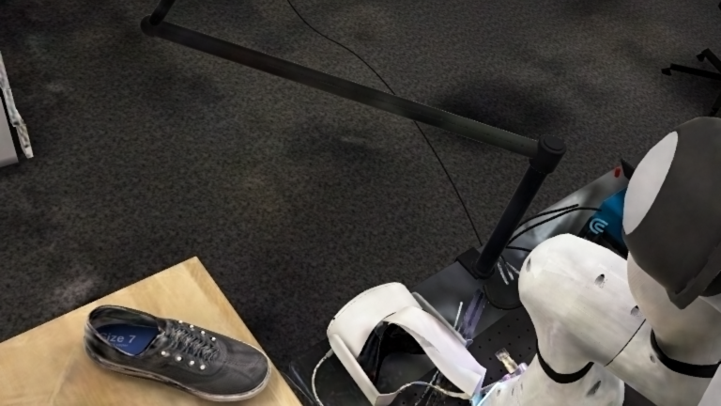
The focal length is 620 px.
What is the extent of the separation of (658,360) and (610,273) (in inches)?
3.73

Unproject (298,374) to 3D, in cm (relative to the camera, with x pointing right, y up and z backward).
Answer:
(-9.6, -26.4, -94.7)

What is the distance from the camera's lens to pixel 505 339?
1050 millimetres

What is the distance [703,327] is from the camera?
51.3 centimetres

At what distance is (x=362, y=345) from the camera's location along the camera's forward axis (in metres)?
0.92

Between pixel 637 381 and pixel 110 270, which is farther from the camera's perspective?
pixel 110 270

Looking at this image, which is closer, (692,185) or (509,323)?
(692,185)

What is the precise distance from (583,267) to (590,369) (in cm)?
14.7

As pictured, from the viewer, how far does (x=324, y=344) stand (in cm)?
99.0

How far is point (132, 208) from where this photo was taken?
2026 mm

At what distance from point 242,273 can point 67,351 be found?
3.797 ft

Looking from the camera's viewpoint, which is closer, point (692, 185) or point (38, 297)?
point (692, 185)

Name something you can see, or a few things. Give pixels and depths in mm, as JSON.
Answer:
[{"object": "grey shoe", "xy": [230, 366], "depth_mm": 764}, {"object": "white curved shell", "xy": [417, 328], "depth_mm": 892}]

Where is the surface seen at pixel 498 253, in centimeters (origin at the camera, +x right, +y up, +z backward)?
(24.6, -8.9, -109.3)

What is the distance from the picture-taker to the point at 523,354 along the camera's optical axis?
103.7 cm

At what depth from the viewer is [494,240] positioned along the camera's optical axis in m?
1.08

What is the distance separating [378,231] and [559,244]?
1.52 m

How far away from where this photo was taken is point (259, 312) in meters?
1.86
